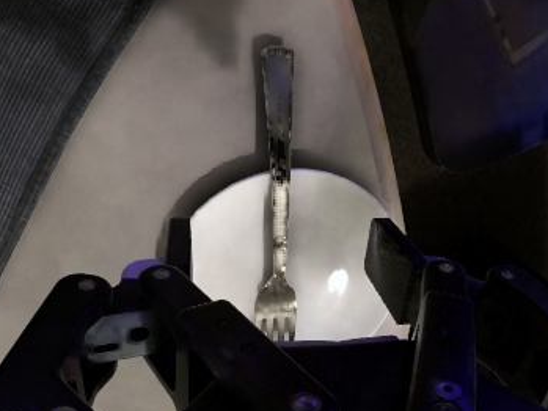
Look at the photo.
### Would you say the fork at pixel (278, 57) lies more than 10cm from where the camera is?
yes

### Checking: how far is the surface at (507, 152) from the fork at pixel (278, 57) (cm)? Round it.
18cm

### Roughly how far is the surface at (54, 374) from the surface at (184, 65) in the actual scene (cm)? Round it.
18cm

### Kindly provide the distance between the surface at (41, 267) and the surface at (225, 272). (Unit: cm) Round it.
11cm

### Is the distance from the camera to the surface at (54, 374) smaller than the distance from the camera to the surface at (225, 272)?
yes

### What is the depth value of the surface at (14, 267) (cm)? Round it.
25cm

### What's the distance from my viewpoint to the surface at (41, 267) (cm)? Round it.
26cm

